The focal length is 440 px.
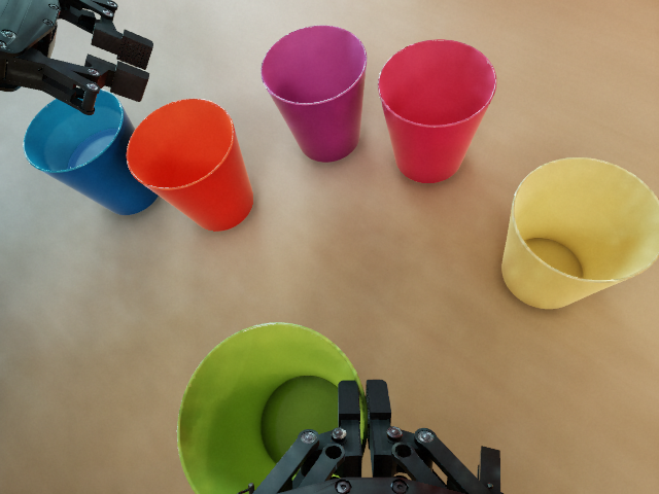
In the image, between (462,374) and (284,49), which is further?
(284,49)

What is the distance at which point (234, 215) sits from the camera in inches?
13.34

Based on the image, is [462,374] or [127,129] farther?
[127,129]

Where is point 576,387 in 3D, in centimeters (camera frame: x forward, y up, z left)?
(27.3, -8.7, -15.2)

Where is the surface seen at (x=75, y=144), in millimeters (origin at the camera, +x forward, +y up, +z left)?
(354, 82, 203)

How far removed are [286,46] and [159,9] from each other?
0.251m

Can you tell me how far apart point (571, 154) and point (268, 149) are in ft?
0.803

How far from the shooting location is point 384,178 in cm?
35.5

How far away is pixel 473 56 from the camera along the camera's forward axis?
11.63 inches

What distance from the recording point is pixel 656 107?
0.348 metres

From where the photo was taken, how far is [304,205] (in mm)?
355

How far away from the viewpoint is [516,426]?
0.268 metres

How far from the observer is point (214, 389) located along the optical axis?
0.641ft

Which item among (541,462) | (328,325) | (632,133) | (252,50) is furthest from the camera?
(252,50)

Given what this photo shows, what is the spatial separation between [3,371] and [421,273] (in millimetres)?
319

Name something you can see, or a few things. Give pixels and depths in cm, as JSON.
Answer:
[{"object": "pinkish-red plastic cup", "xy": [421, 90], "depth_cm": 33.3}, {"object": "red plastic cup", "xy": [173, 166], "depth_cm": 34.1}, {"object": "yellow plastic cup", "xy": [614, 213], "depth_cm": 26.0}, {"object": "purple plastic cup", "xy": [299, 66], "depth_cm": 34.5}]

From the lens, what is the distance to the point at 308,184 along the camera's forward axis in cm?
36.3

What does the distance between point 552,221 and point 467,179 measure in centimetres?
7.3
